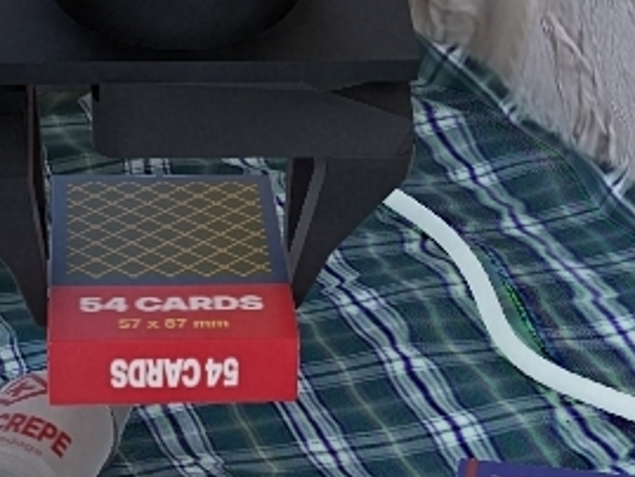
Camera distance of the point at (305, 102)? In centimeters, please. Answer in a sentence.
The point at (305, 102) is at a depth of 48.9 centimeters.
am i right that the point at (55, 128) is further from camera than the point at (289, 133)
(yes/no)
Yes
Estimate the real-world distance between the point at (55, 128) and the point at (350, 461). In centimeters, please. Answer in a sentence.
A straight line from the point at (55, 128) to the point at (350, 461) would be 24.0 centimeters long.
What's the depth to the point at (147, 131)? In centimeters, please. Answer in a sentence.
The camera sees the point at (147, 131) at a depth of 48.6 centimeters.
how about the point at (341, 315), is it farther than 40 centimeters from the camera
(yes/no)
Yes
